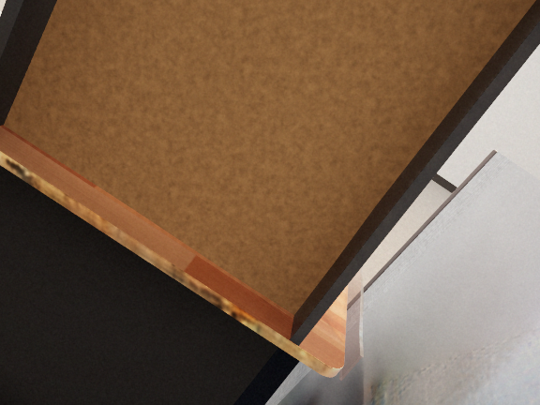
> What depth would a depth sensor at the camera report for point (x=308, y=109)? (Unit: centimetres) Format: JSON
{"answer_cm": 40.6}
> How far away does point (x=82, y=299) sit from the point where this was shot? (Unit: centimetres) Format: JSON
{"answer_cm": 45.9}
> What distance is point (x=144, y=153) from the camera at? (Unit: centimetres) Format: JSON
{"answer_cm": 44.2}
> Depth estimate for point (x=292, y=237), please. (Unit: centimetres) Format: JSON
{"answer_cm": 44.1}
